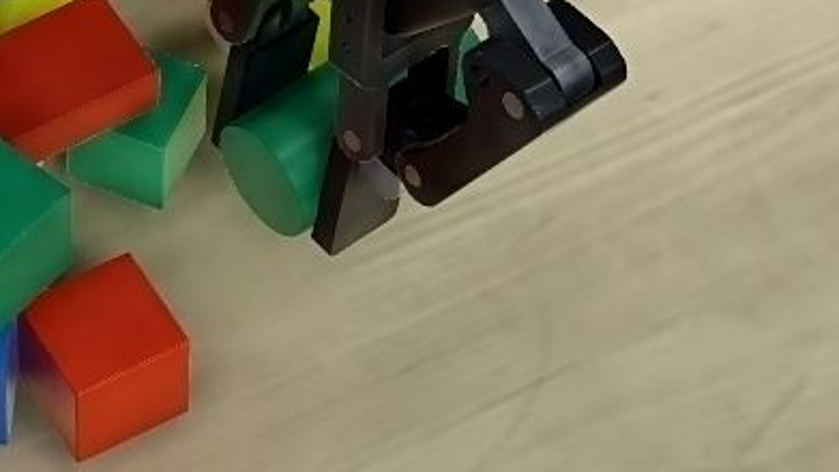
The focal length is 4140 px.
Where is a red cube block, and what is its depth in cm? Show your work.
Location: (134, 382)
Edge pixels: (66, 281), (142, 433)
Size in pixels = √((142 − 66)² + (433 − 281)²) = 170 px
Real size ≈ 4.0 cm
Distance from the camera = focal length × real size ÷ size in pixels = 4140 × 4.0 ÷ 170 = 97.4 cm
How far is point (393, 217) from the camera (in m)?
0.997
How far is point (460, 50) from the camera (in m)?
0.950
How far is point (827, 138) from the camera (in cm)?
101.5
